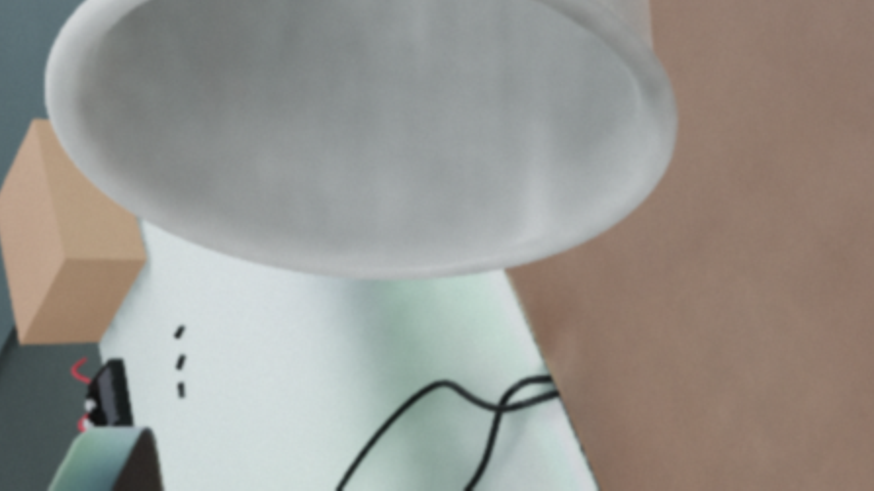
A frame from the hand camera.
Q1. How far should I advance the hand so its fingertips are level with the white cup at 403,81? Reply in plain English.
A1. 13 centimeters more.

Q2. Say whether the surface at 335,231 is less than 20 centimeters from the pincer tips. Answer yes or no.
A2. Yes.

Q3. Would a move to the left bring the gripper in line with the white cup at 403,81? Answer yes or no.
A3. Yes.

